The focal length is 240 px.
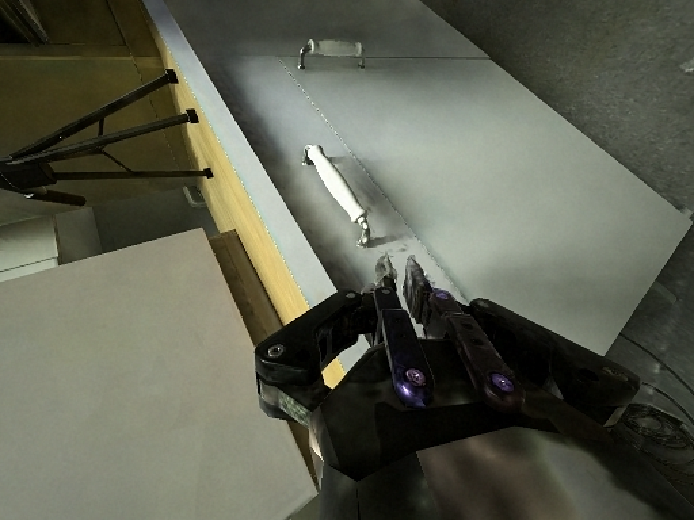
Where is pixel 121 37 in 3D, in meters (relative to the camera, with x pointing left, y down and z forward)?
(0.338, -0.334, 0.366)

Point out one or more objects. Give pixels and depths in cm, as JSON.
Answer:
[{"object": "small black tripod", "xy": [26, 174], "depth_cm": 27.6}]

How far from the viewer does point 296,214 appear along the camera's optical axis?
0.258 meters

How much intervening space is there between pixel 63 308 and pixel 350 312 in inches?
14.84

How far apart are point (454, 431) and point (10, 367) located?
42.3 centimetres

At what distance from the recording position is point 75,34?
34.2cm

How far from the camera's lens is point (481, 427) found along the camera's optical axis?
0.213 feet

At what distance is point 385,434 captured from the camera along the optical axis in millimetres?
62

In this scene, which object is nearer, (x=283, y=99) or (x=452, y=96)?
(x=283, y=99)

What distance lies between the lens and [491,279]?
0.937 ft

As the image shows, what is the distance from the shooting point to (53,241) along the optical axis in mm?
804

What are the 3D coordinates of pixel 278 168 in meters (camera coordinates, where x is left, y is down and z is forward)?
(0.080, -0.106, 0.284)

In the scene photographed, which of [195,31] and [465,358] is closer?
[465,358]

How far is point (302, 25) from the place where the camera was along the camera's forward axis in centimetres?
48.8

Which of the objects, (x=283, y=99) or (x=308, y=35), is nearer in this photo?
(x=283, y=99)

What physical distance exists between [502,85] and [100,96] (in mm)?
844

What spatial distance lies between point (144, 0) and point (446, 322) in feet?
1.870

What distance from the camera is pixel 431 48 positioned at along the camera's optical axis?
1.981 ft
